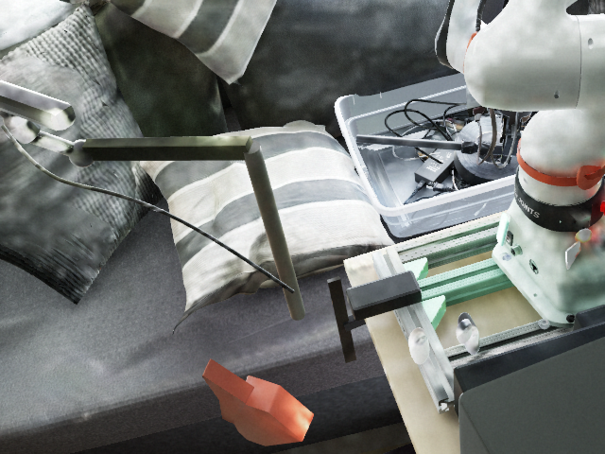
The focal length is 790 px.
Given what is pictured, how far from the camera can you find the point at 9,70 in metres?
1.59

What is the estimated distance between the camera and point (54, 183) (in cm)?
158.6

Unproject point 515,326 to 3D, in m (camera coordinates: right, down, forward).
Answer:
(0.313, 0.146, 1.158)

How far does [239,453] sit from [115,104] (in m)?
0.84

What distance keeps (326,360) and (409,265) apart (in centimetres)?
38.2

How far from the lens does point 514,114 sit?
1542 millimetres

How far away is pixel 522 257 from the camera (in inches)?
45.23

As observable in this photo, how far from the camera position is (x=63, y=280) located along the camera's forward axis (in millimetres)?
1641

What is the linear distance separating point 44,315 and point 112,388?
27.6 cm

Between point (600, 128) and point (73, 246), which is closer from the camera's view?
point (600, 128)

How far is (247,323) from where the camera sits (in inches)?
62.61

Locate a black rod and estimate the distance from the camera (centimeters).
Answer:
[386, 140], 168.4 centimeters

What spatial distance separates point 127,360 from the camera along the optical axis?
1.58 m

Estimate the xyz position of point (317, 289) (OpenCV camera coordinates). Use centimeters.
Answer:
(3.0, 12.9, 162.0)

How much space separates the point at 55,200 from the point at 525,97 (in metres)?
1.01

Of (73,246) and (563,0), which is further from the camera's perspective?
(73,246)

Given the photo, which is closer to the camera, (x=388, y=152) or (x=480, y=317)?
(x=480, y=317)

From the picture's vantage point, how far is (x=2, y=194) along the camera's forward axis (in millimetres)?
1563
